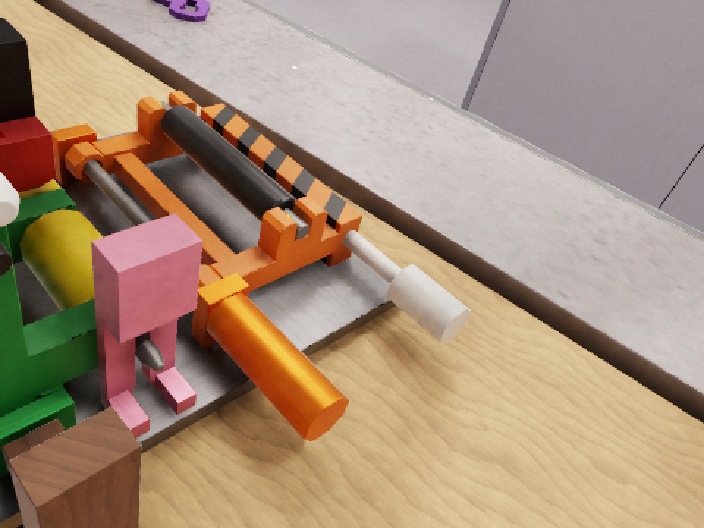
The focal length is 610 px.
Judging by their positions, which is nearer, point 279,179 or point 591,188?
point 279,179

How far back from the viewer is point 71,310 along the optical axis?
0.155m

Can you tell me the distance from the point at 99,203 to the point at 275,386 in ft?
0.387

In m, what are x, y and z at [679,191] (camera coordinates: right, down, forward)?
(0.778, -0.173, 1.508)

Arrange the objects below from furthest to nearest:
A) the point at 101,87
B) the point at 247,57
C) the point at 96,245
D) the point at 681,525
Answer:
the point at 247,57, the point at 101,87, the point at 681,525, the point at 96,245

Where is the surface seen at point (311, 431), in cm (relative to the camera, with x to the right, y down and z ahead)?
(-1.1, 4.7, 16.9)

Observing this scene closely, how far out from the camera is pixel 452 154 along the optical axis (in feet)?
1.094

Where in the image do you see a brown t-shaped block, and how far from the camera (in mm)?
(47, 474), 114 mm

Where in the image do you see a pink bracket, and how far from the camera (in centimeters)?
[137,263], 13.2 centimeters

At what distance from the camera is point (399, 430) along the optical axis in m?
0.201

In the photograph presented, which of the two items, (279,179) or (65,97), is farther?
(65,97)

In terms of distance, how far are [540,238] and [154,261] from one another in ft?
0.675

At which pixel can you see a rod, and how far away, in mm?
(269,345), 177 mm

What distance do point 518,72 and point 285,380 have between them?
159.1 cm

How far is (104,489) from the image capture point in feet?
0.403

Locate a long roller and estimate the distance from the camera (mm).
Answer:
(236,170), 218 mm

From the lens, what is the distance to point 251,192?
0.700 feet

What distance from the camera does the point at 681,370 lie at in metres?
0.245

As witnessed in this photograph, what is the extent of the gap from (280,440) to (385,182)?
0.490 ft

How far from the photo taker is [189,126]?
0.761 feet

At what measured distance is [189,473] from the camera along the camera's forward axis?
0.566ft
